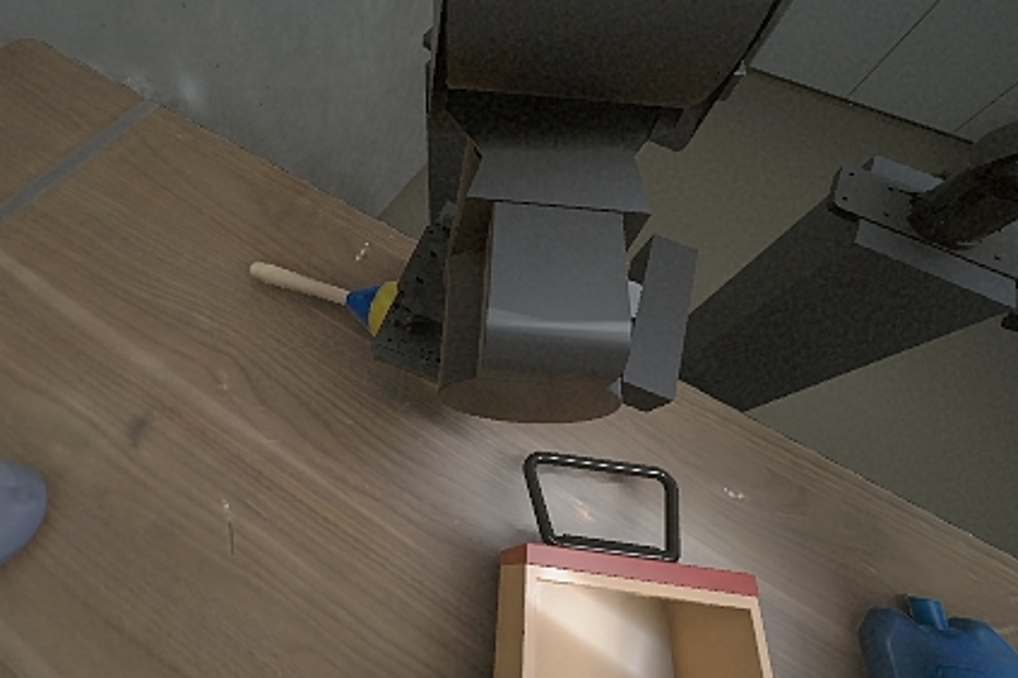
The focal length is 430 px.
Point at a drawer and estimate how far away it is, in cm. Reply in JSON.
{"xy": [569, 676], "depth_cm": 25.6}
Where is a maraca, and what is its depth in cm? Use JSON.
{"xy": [371, 304], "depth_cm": 32.2}
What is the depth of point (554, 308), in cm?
10.3
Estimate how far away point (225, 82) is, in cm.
77.1
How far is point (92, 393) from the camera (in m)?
0.335
